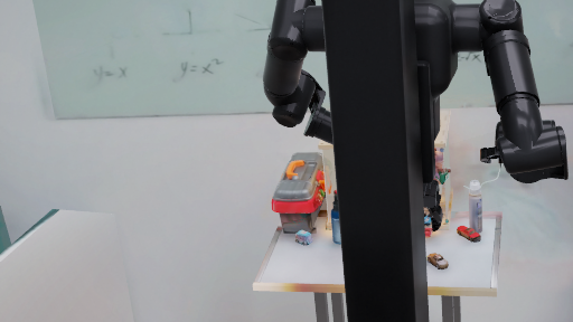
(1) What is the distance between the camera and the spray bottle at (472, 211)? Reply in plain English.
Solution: Looking through the camera, the spray bottle at (472, 211) is about 9.9 feet away.
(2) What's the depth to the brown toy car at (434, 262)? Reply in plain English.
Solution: As far as I can tell, the brown toy car at (434, 262) is 9.6 feet from the camera.
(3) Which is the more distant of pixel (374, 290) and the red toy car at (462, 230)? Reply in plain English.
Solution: Comparing how far pixel (374, 290) and the red toy car at (462, 230) are from the camera, the farther is the red toy car at (462, 230).
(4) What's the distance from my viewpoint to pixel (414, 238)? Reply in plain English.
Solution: The distance between the lens and pixel (414, 238) is 7.9 feet.
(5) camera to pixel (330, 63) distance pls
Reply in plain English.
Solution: The camera is separated from pixel (330, 63) by 7.4 feet.
